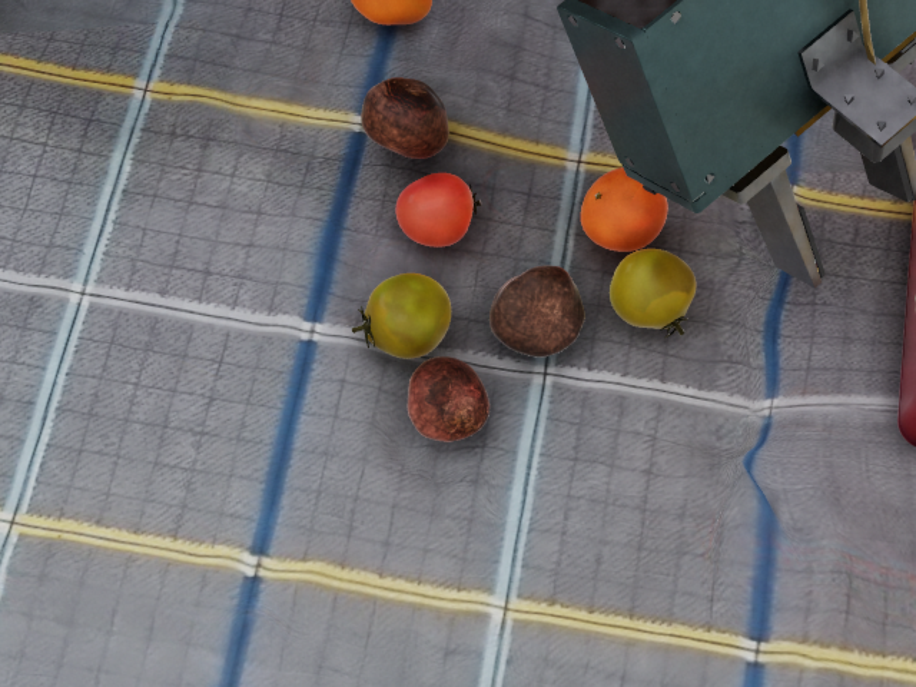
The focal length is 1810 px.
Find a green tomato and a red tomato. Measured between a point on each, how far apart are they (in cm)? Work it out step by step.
Green tomato: at (418, 311), depth ≈ 77.4 cm
Red tomato: at (432, 202), depth ≈ 80.2 cm
Offset in the image plane ≈ 4.9 cm
Depth offset = 80.2 - 77.4 = 2.8 cm
Straight-line distance = √(offset in the image plane² + depth offset²) = √(4.9² + 2.8²) = 5.6 cm
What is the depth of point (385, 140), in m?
0.81
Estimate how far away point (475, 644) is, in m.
0.75
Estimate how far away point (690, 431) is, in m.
0.79
